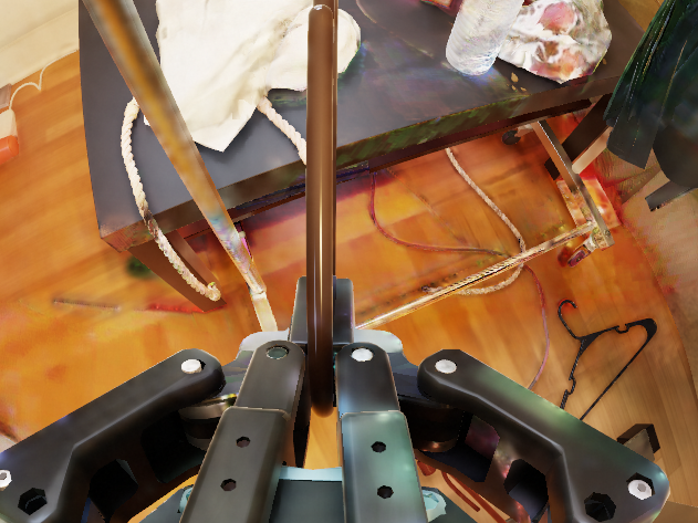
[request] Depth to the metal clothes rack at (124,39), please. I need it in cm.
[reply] Looks like 18.8 cm.
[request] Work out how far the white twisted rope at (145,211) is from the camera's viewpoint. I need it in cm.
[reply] Somewhere near 40.4 cm.
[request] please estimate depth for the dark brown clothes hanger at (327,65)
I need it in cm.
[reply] Roughly 9.3 cm.
